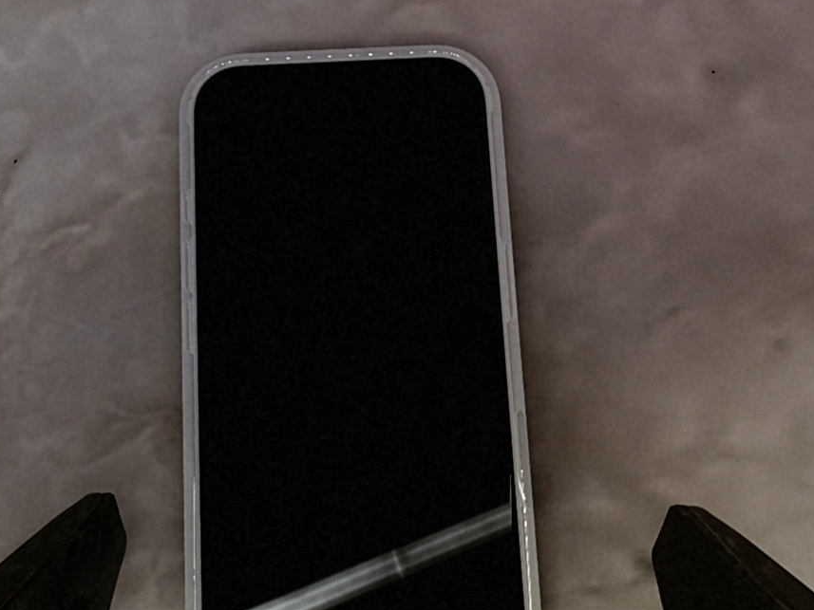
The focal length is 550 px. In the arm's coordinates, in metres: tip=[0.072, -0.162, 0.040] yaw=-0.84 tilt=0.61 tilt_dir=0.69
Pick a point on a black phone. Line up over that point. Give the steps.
Black phone: pixel (295, 326)
Spot straight below the gripper: (377, 487)
Offset right in the picture: about -0.019 m
Offset up in the picture: about 0.034 m
Picture right, in the arm's axes = (cos(yaw), sin(yaw)) = (cos(-0.84), sin(-0.84)) = (0.667, -0.745)
Picture up, in the arm's axes = (-sin(yaw), cos(yaw)) = (0.745, 0.667)
Move = offset right * picture right + offset up * picture up = -0.019 * (0.667, -0.745) + 0.034 * (0.745, 0.667) = (0.013, 0.037) m
New position = tip + move = (0.072, -0.162) + (0.013, 0.037) = (0.085, -0.125) m
Distance to move = sqrt(0.013^2 + 0.037^2) = 0.039 m
Already lined up (within 0.02 m)? 0.039 >= 0.02, so no
